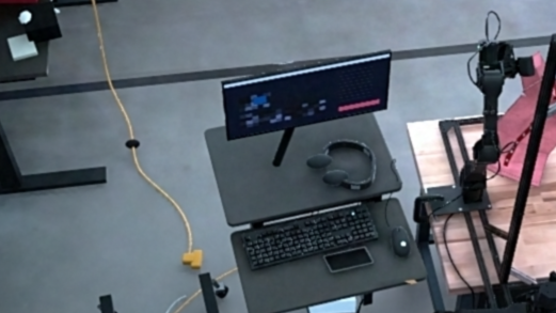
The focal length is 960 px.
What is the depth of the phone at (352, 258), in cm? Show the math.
True span ≈ 14.9 cm
Opposite edges: (326, 265), (370, 255)
Apparent span = √((370 − 326)² + (265 − 255)²) = 45 px
Distance = focal length × true span ÷ apparent span = 960 × 14.9 ÷ 45 = 317.9 cm
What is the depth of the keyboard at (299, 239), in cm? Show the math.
True span ≈ 43.9 cm
Opposite edges: (246, 253), (372, 221)
Apparent span = √((372 − 246)² + (253 − 221)²) = 130 px
Distance = focal length × true span ÷ apparent span = 960 × 43.9 ÷ 130 = 324.2 cm
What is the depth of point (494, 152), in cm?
303.6
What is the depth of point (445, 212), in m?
3.357
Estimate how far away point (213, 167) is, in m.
3.334
